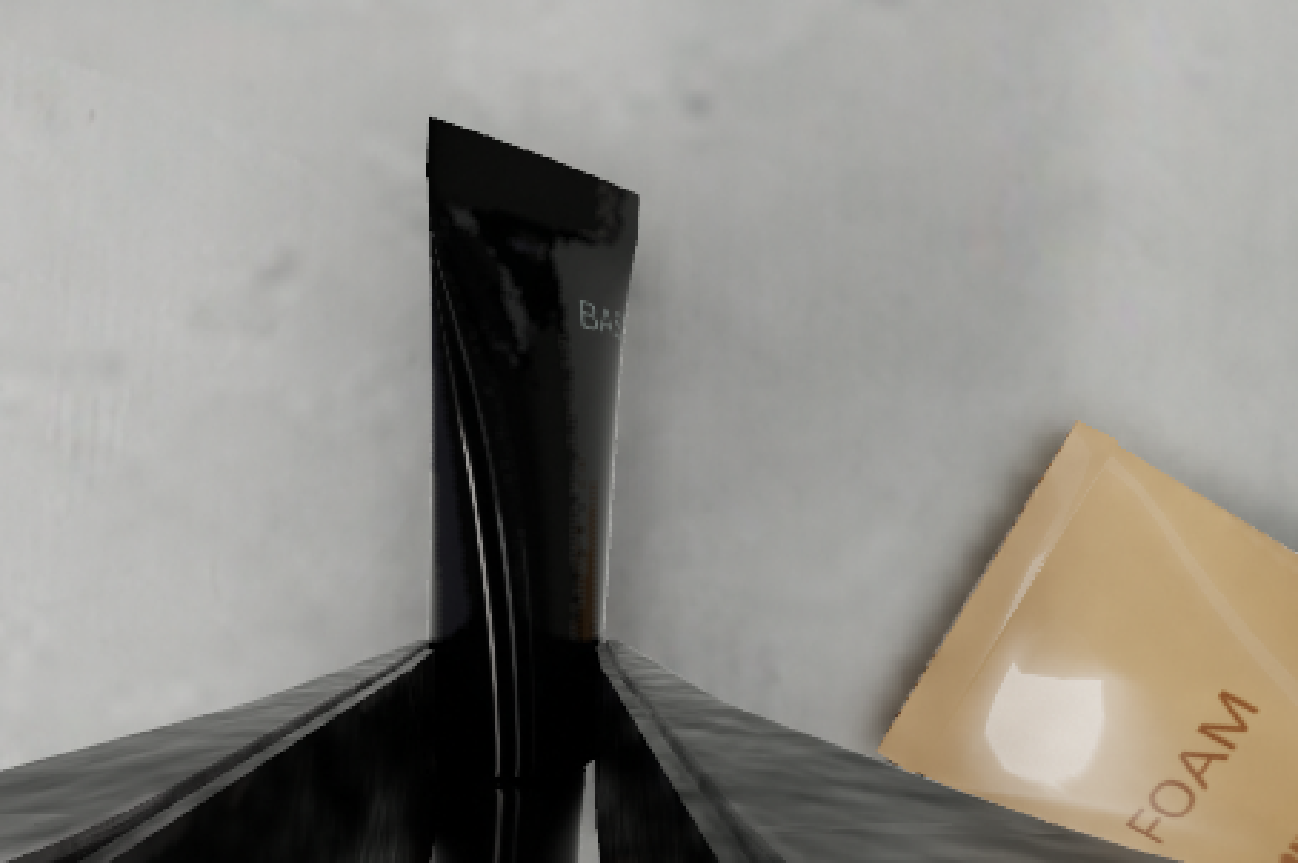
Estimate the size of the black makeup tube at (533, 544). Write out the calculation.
True size ≈ 6.2 cm
Opposite edges: (533, 152), (533, 776)
Size in the image = 776 − 152 = 624 px
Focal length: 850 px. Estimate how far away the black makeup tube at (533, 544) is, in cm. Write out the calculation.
Depth = focal length × true size / size in the image = 850 × 6.2 / 624 = 8.4 cm
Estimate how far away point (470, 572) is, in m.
0.08
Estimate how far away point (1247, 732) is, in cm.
10.3
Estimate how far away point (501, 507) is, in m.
0.08
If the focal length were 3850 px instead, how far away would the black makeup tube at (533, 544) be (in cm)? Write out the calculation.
Depth = focal length × true size / size in the image = 3850 × 6.2 / 624 = 38.3 cm
